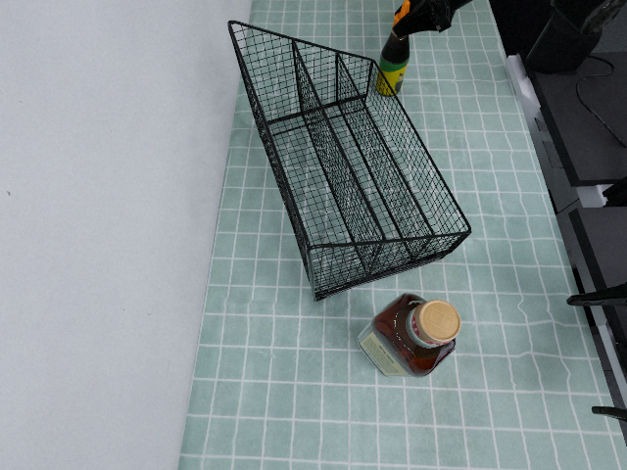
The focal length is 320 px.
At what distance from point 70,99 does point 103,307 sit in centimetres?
17.2

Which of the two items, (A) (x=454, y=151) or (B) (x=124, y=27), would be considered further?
(A) (x=454, y=151)

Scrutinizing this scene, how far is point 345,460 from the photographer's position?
0.434 meters

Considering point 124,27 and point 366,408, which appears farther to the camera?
point 366,408

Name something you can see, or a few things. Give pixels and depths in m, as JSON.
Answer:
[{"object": "black wire rack", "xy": [343, 286], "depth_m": 0.478}, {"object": "large brown seasoning bottle", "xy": [406, 332], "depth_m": 0.287}]

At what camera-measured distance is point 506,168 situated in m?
0.614

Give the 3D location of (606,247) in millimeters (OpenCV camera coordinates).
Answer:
(461, 19, 510)

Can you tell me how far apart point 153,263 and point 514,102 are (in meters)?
0.746

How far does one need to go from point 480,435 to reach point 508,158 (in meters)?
0.481

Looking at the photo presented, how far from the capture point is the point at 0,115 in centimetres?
19.4

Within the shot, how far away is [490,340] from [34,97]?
1.927 feet

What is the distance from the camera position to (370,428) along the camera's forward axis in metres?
0.448

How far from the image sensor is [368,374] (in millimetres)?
477

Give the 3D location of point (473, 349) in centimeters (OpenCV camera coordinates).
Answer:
(24.0, 17.1, 48.7)

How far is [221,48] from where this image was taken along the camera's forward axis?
1.977 ft

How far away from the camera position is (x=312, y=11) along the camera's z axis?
2.678 feet

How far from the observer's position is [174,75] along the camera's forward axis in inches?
16.41

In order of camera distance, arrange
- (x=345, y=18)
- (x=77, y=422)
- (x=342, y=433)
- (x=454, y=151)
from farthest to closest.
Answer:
(x=345, y=18), (x=454, y=151), (x=342, y=433), (x=77, y=422)
